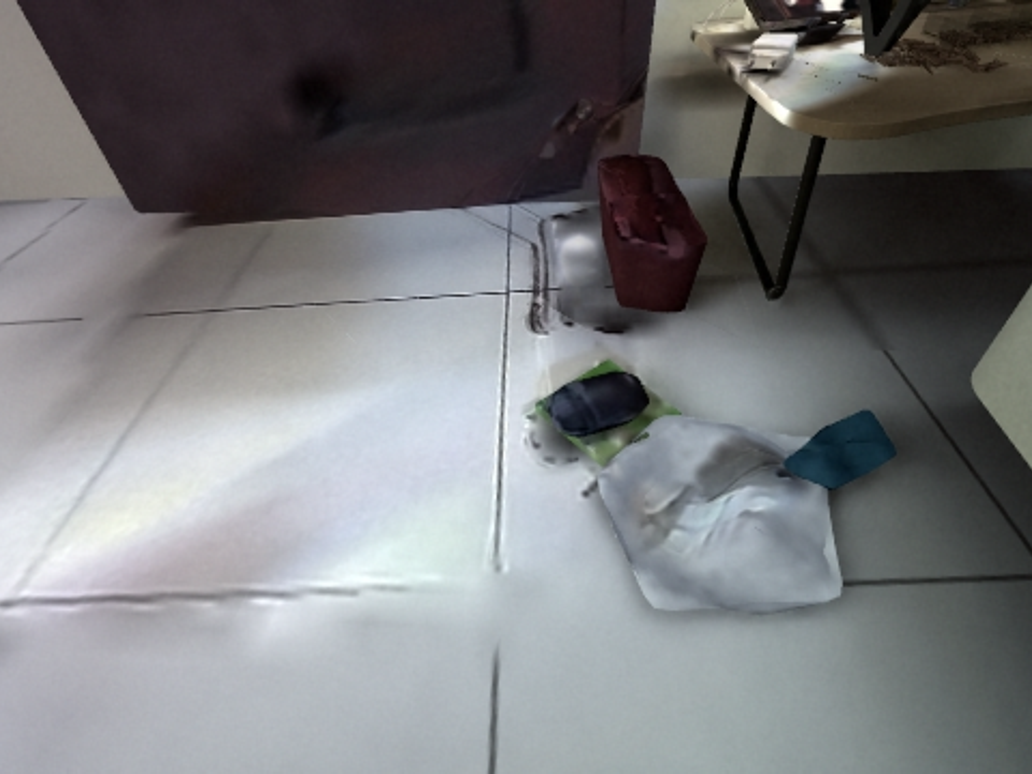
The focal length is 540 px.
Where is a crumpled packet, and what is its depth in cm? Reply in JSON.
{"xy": [708, 510], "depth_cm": 44.8}
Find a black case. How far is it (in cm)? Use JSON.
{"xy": [588, 403], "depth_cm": 50.4}
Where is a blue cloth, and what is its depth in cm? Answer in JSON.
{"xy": [820, 456], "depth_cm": 44.6}
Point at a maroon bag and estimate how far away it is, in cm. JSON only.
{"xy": [661, 220], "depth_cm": 61.2}
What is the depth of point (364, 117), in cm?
80.5
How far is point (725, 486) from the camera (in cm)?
45.5
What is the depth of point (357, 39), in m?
0.735
